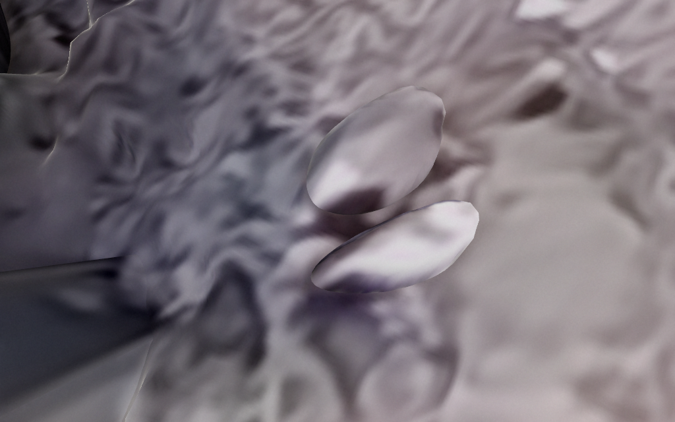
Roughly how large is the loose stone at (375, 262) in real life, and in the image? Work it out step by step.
Physical size ~ 5.5 cm
Edges: (319, 287), (479, 219)
Apparent size = sqrt((479 - 319)**2 + (287 - 219)**2) = 174 px
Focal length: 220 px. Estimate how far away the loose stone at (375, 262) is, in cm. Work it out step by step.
Depth = focal length * physical size / apparent size = 220 * 5.5 / 174 = 7.0 cm
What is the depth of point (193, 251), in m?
0.103
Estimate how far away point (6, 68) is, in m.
0.147
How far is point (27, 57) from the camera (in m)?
0.147
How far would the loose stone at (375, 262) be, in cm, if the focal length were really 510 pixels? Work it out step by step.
Depth = focal length * physical size / apparent size = 510 * 5.5 / 174 = 16.1 cm
